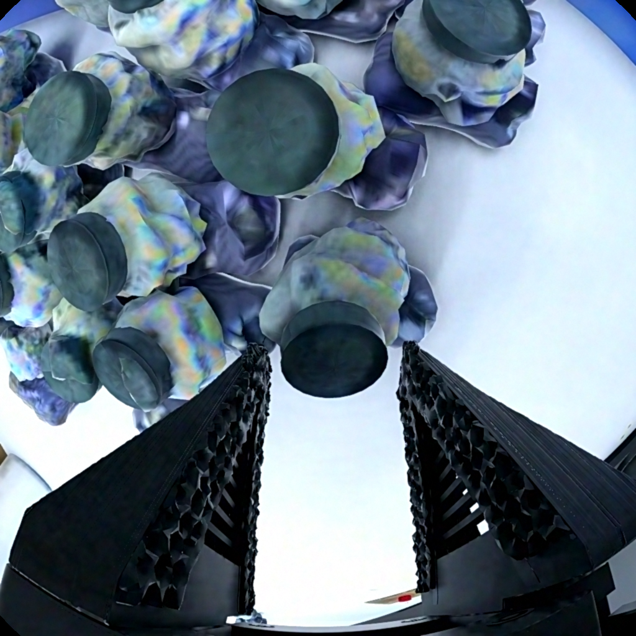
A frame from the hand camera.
1. Range to the point at 233,453 in cm?
5.5
2. i need the depth for the point at 371,156
Use cm.
9.4
3. camera to the point at 573,269 distance pls
Use cm.
12.8
4. what depth is the point at 174,45 at
Use cm.
5.3
5. is the point at 179,38 nearer to camera compared to the point at 30,375
Reply YES or NO.
YES
